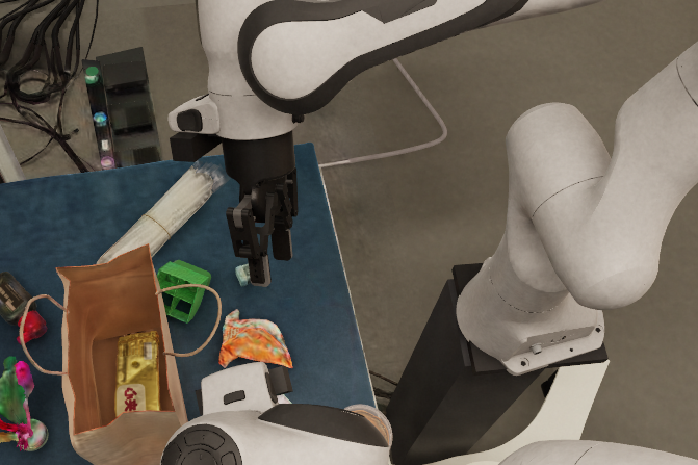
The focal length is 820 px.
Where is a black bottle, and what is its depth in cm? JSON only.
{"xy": [3, 284], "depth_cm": 113.2}
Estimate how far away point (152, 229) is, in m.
1.194
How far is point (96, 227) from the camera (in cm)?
122.9
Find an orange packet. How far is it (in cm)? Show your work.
Pixel: (259, 343)
Endpoints: (223, 338), (283, 338)
Size in pixels = 283 - 223 = 60 px
True size ≈ 8.4 cm
Distance = focal length * true size / size in pixels = 820 * 8.4 / 60 = 114.8 cm
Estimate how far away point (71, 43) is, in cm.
226.1
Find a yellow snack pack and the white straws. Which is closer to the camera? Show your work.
Yellow snack pack: pixel (137, 381), depth ≈ 108.0 cm
White straws: pixel (196, 188), depth ≈ 123.5 cm
Depths: 108.0 < 123.5
Closer: yellow snack pack
